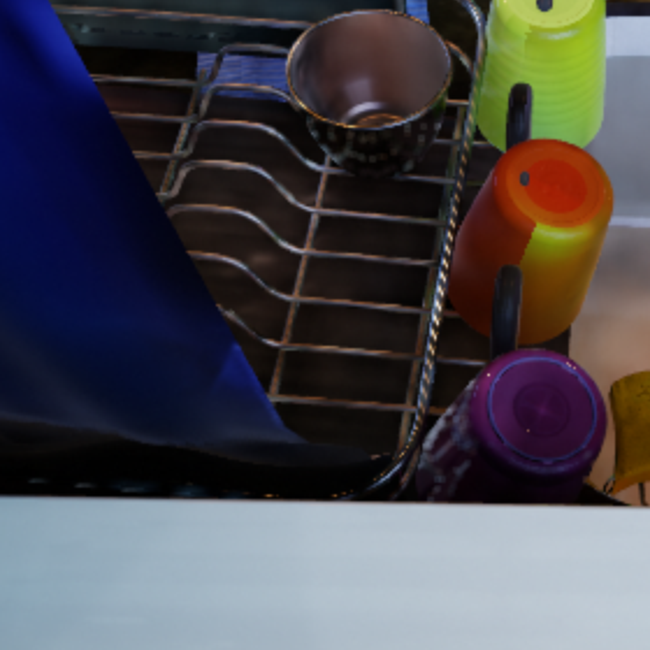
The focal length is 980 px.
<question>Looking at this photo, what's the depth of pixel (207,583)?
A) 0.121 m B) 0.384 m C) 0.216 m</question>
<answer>C)</answer>
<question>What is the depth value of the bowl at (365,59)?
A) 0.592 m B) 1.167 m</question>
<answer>A)</answer>
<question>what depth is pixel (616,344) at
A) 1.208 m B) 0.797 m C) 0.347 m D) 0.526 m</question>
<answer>B)</answer>
